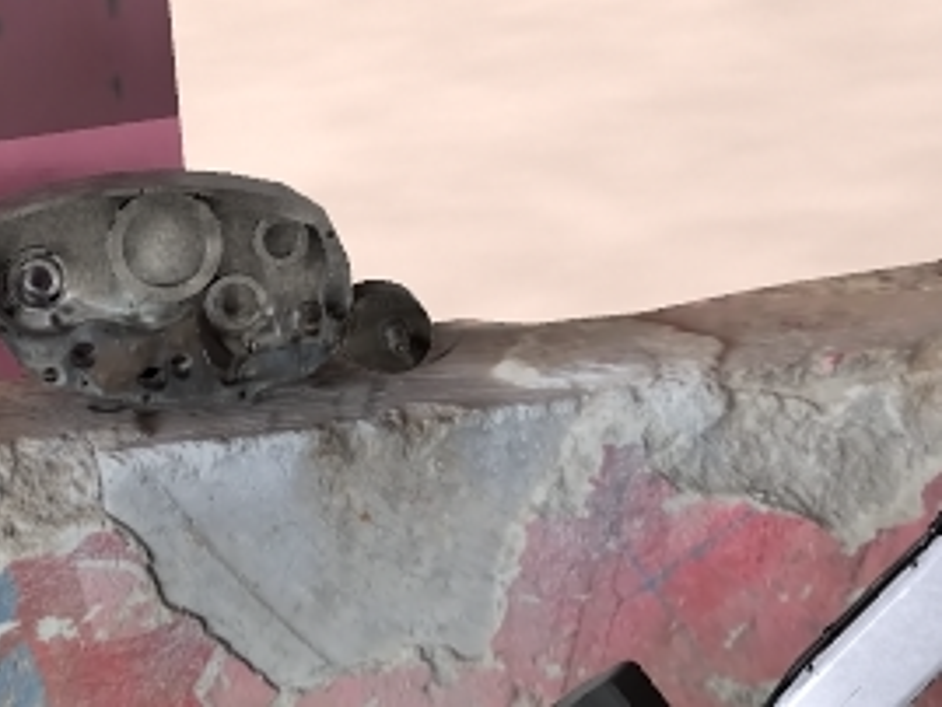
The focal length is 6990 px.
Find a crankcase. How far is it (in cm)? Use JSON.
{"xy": [250, 257], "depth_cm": 429.8}
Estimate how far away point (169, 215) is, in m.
4.293
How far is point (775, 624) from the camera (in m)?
4.291
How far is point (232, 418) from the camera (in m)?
4.266
